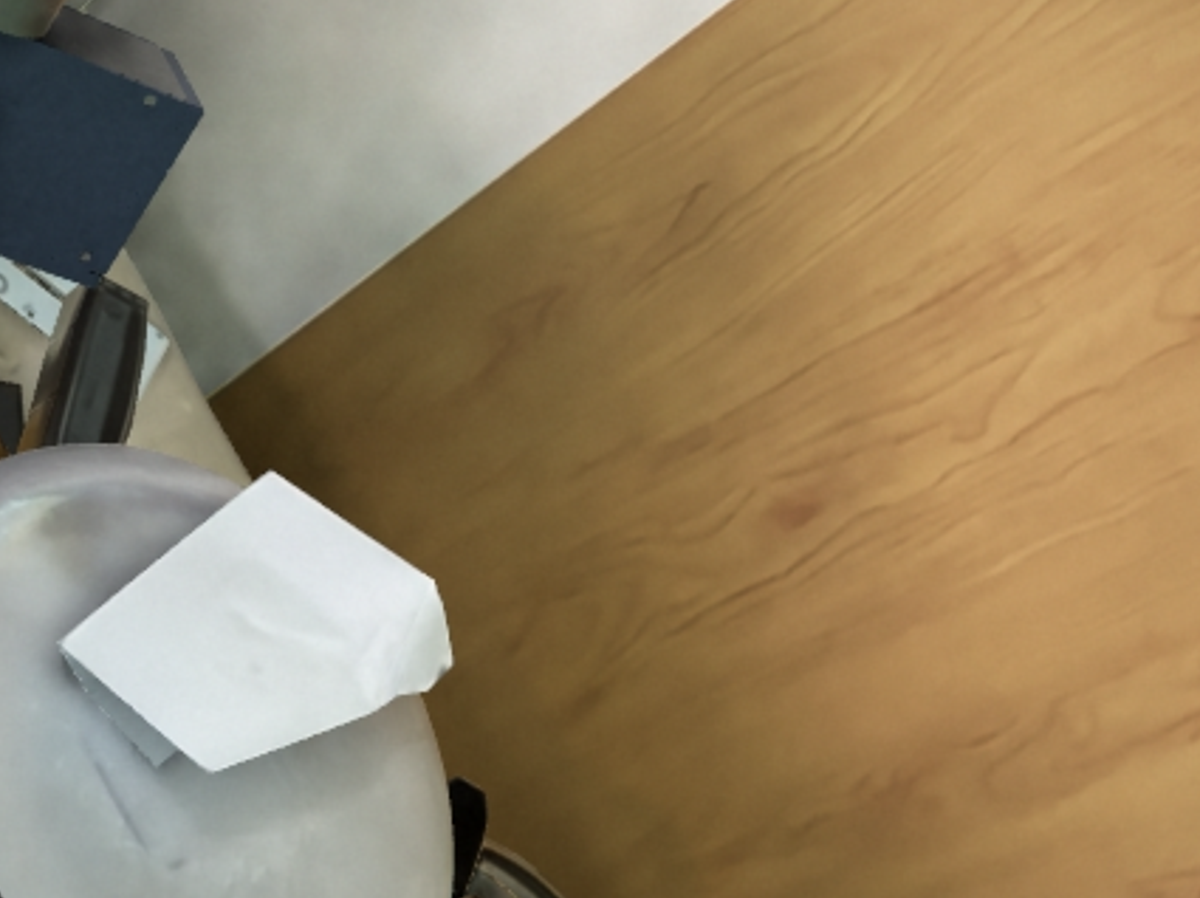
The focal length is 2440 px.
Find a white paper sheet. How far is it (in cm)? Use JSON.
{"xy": [230, 684], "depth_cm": 73.8}
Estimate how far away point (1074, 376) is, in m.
1.159
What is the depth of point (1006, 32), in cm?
113.7
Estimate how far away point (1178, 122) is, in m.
1.095
